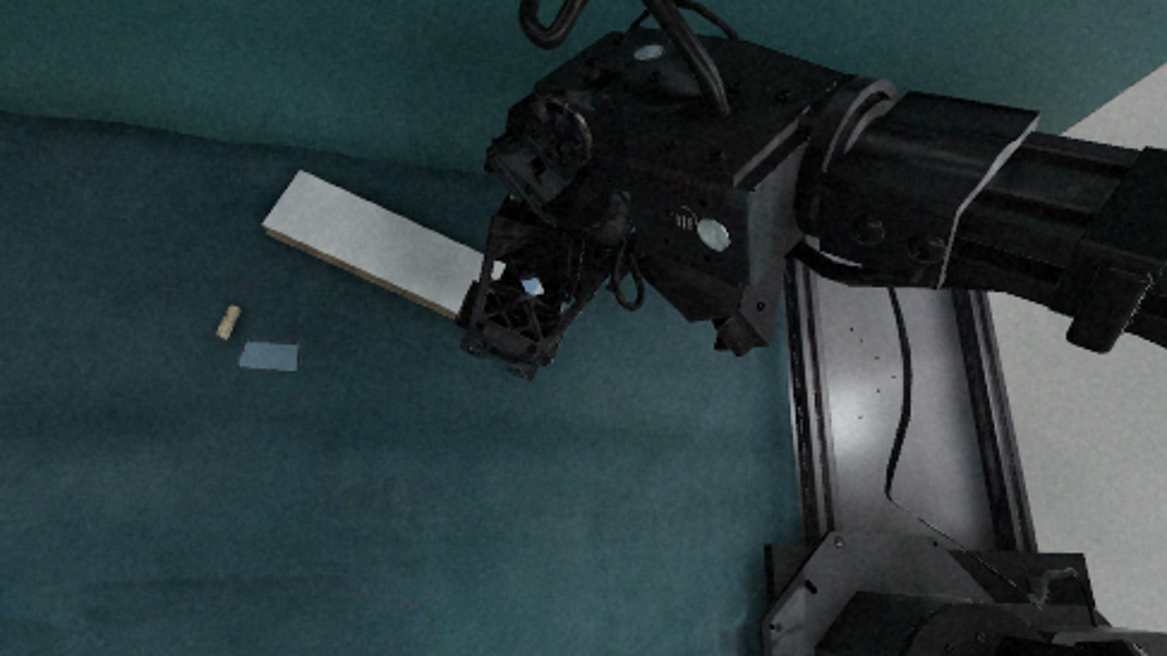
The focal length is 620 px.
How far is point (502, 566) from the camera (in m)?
0.426
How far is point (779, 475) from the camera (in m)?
0.486
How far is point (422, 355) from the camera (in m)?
0.460
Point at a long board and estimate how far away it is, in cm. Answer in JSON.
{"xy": [341, 216], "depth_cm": 46.3}
